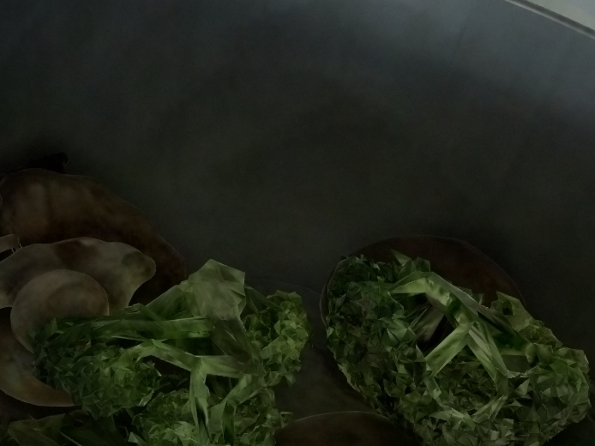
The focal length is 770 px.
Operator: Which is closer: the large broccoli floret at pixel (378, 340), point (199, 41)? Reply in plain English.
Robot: Comparing how far the large broccoli floret at pixel (378, 340) and point (199, 41) are from the camera, the nearer is the large broccoli floret at pixel (378, 340).
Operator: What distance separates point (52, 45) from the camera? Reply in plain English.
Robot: In this image, the depth of point (52, 45) is roughly 18.2 cm.
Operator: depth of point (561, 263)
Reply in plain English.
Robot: The range from the camera to point (561, 263) is 22.0 cm.
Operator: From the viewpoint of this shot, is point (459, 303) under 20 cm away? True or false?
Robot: true
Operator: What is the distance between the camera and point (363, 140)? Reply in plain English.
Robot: From the look of it, point (363, 140) is 23.3 cm from the camera.
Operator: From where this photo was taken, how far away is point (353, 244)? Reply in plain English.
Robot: The depth of point (353, 244) is 25.2 cm.
